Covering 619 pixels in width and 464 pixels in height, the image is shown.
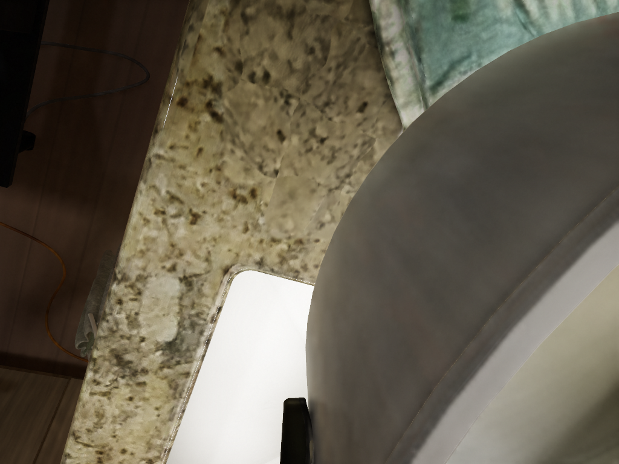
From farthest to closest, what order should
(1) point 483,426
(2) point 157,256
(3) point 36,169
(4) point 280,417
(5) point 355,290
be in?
(3) point 36,169
(4) point 280,417
(2) point 157,256
(1) point 483,426
(5) point 355,290

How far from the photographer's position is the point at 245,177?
34.9cm

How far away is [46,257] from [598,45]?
133.7 cm

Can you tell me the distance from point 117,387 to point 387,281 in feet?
1.219

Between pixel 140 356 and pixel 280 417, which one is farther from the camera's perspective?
pixel 280 417

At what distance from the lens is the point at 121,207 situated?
1.189 metres

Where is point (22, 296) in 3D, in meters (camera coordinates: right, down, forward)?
(-0.768, 0.174, 1.219)

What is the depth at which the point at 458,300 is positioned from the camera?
66 millimetres

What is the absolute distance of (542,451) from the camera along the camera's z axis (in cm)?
22.4

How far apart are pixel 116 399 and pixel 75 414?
39mm

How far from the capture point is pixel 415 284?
80 mm

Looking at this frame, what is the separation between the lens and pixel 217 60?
12.44 inches

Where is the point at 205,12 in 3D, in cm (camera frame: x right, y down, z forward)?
(-7.0, -14.6, 30.4)

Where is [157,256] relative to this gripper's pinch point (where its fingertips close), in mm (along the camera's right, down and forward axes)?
(-122, -38, 218)

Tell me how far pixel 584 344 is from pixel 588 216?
7.23 inches

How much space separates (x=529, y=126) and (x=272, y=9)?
0.274 metres

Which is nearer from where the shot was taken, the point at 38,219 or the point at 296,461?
the point at 296,461

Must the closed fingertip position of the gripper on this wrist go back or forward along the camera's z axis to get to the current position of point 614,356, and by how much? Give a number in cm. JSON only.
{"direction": "forward", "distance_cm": 7.0}

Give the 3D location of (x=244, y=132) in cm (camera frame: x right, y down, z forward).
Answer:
(-4.8, -7.3, 33.7)

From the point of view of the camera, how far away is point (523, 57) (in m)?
0.117

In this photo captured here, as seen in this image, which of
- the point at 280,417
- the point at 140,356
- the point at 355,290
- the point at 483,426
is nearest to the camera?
the point at 355,290

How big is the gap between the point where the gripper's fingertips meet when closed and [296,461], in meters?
0.029

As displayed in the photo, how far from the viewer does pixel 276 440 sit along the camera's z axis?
0.660 meters

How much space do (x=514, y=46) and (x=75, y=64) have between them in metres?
1.027

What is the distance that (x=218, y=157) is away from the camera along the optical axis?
34.0cm

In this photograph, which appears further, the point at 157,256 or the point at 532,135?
the point at 157,256

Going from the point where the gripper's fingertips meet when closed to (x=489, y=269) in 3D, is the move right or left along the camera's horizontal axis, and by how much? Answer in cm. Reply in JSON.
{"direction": "right", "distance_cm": 2.3}
